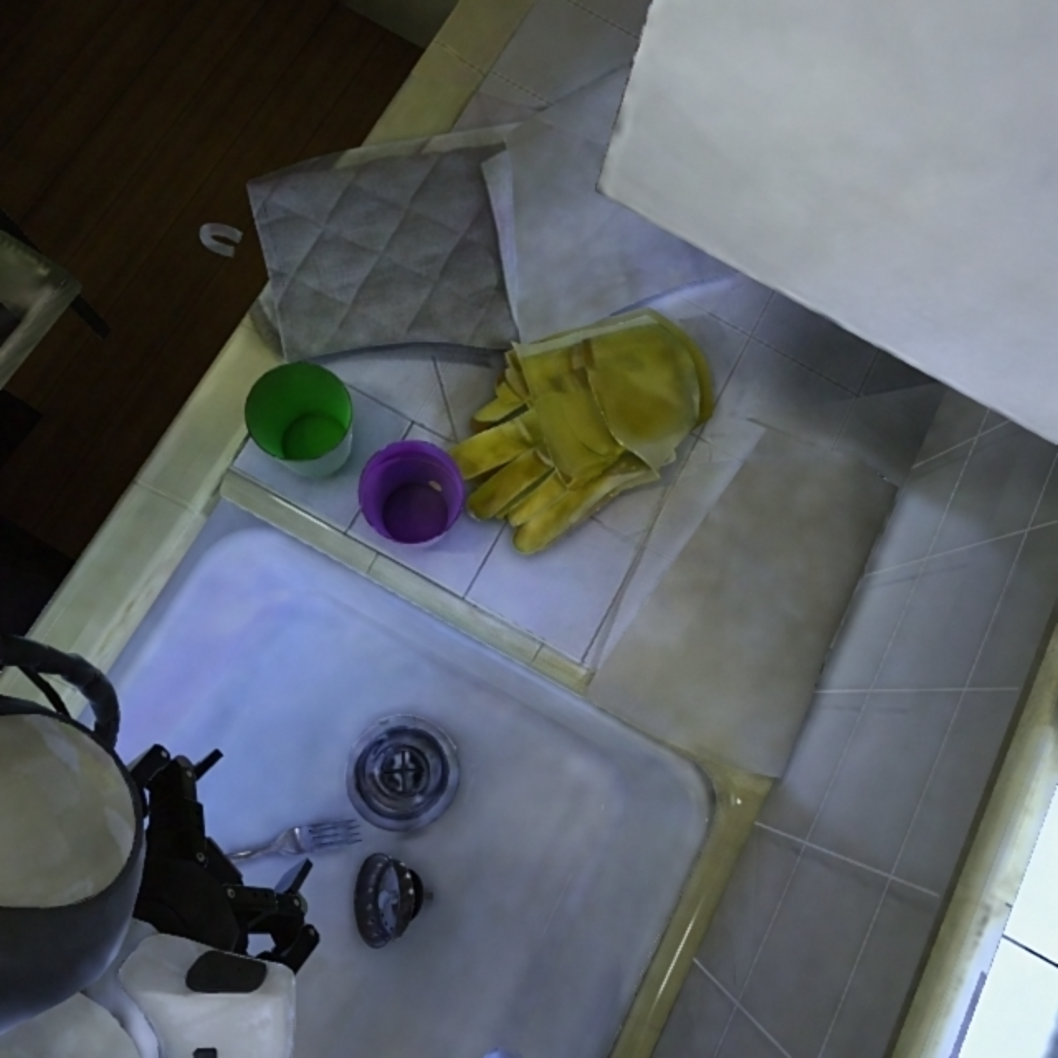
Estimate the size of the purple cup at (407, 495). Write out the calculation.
Real span ≈ 7.8 cm
Edges: (373, 530), (449, 454)
Apparent span = √((449 - 373)² + (530 - 454)²) = 107 px
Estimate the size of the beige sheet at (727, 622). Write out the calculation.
Real span ≈ 28.3 cm
Edges: (677, 747), (801, 441)
Apparent span = √((801 - 677)² + (747 - 441)²) = 330 px
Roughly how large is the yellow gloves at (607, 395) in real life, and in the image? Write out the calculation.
Real span ≈ 22.8 cm
Edges: (472, 479), (693, 343)
Apparent span = √((693 - 472)² + (479 - 343)²) = 259 px
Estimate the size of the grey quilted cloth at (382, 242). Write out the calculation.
Real span ≈ 20.8 cm
Edges: (263, 250), (513, 235)
Apparent span = √((513 - 263)² + (250 - 235)²) = 250 px
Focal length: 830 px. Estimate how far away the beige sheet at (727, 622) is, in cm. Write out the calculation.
Distance = focal length · real span / apparent span = 830 · 28.3 / 330 = 71.2 cm
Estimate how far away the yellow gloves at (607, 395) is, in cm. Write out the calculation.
Distance = focal length · real span / apparent span = 830 · 22.8 / 259 = 73.1 cm
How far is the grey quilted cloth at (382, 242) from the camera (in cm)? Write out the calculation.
Distance = focal length · real span / apparent span = 830 · 20.8 / 250 = 69.1 cm
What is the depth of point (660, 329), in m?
0.709
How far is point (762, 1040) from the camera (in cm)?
49.7
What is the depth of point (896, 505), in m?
0.725
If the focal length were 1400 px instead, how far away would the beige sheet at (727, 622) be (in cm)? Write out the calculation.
Distance = focal length · real span / apparent span = 1400 · 28.3 / 330 = 120.1 cm
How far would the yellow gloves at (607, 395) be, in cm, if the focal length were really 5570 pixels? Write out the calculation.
Distance = focal length · real span / apparent span = 5570 · 22.8 / 259 = 490.3 cm
